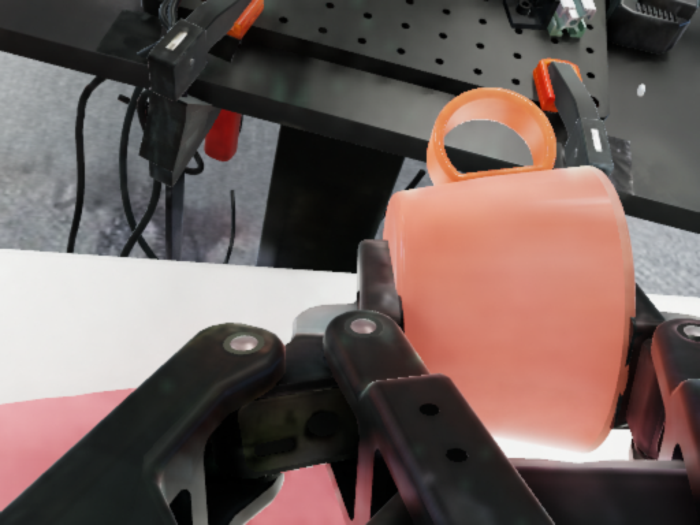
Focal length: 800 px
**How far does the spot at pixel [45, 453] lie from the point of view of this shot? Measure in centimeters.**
Roughly 29.0 centimeters.

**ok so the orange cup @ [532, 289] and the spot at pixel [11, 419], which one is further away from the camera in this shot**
The spot at pixel [11, 419] is further.

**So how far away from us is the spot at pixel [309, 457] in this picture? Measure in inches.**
4.9 inches or so.

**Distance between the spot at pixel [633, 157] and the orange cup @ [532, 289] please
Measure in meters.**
Roughly 0.408 meters.

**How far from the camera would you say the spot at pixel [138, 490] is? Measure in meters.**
It's about 0.088 meters away.

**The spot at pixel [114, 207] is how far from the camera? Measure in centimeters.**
Roughly 131.9 centimeters.

